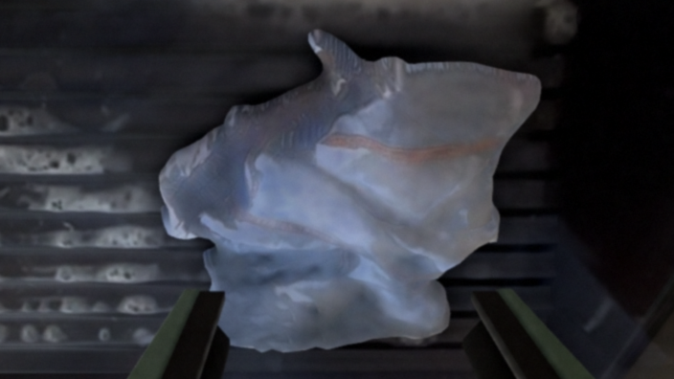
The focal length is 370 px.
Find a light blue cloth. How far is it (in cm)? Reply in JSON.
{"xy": [329, 234], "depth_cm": 17.2}
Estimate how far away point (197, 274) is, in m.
0.201
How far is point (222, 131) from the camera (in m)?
0.175
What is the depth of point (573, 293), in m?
0.191
